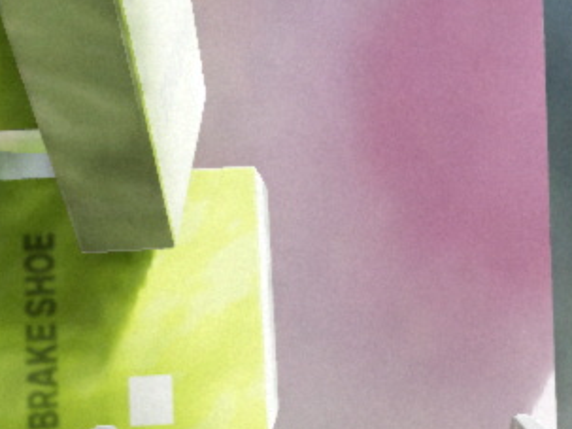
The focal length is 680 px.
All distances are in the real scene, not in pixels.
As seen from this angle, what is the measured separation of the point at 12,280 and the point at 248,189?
4.28 inches

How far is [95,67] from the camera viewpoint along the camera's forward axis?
21.1cm

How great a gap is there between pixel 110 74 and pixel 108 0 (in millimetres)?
23

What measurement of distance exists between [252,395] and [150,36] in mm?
152

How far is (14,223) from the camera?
0.301m

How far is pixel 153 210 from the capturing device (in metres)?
0.245

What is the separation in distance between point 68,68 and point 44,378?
5.76 inches

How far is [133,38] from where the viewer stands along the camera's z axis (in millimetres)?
210

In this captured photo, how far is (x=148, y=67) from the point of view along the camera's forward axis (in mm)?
228

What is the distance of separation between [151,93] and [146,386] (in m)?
0.130

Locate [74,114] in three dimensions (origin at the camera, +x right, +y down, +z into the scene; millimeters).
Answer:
(-67, -32, 221)

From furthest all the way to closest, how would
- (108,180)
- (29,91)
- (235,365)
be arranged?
(235,365) → (108,180) → (29,91)

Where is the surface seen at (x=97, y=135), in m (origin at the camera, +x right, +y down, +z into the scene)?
(-0.062, -0.026, 0.226)

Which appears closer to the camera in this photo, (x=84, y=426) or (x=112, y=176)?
(x=112, y=176)

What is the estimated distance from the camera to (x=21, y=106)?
25.9 centimetres

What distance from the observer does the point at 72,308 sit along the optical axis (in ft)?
0.974

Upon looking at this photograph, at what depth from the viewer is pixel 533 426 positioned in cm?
9.7

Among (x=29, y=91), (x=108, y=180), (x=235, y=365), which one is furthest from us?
(x=235, y=365)

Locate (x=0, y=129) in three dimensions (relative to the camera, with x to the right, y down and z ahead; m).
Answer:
(-0.106, -0.032, 0.260)

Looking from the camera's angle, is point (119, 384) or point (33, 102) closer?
point (33, 102)

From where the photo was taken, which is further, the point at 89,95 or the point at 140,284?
the point at 140,284

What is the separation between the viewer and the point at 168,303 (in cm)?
29.5
